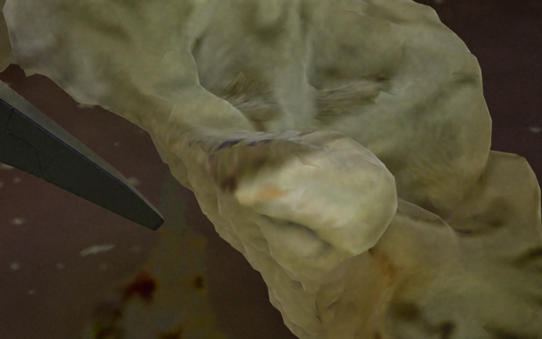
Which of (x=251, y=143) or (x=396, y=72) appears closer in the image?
(x=251, y=143)

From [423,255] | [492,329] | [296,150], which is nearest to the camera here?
[296,150]

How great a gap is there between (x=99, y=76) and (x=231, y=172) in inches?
2.68

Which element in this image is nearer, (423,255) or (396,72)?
(423,255)

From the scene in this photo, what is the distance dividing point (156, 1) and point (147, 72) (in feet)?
0.07

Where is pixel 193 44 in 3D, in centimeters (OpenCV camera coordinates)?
(-2.1, -3.4, 42.7)

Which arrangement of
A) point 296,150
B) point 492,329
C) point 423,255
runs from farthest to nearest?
1. point 492,329
2. point 423,255
3. point 296,150

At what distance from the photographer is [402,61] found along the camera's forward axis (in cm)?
43.5

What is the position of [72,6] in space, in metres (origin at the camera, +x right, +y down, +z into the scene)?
(-0.053, -0.044, 0.420)

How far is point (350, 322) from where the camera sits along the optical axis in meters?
0.40

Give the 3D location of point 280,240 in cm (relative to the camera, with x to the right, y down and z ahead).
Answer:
(0.2, 1.6, 35.8)

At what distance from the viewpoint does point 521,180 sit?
430 millimetres

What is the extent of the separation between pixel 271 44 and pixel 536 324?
4.17 inches

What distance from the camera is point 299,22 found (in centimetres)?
44.3

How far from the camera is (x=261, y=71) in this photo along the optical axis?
17.08 inches

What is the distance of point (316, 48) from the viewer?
44.9 cm

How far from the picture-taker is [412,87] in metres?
0.43

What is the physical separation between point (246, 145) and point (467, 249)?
0.275 feet

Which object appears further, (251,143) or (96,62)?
(96,62)

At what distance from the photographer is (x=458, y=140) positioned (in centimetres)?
41.7

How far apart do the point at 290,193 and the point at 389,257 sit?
53 mm

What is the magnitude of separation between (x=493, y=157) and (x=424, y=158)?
0.84 inches

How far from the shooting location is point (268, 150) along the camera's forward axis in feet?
1.16
